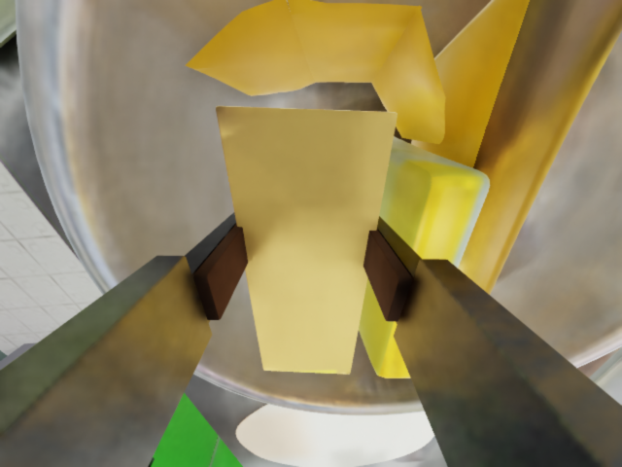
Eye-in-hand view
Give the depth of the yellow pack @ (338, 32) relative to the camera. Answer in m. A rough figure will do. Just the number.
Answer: 0.06
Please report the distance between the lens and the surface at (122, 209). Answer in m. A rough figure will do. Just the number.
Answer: 0.08
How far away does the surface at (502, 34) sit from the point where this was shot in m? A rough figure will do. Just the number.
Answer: 0.06
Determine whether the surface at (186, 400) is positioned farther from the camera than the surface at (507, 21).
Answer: yep
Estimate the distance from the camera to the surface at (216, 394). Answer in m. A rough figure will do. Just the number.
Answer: 0.33
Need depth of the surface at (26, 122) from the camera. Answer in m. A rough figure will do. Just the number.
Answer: 0.14
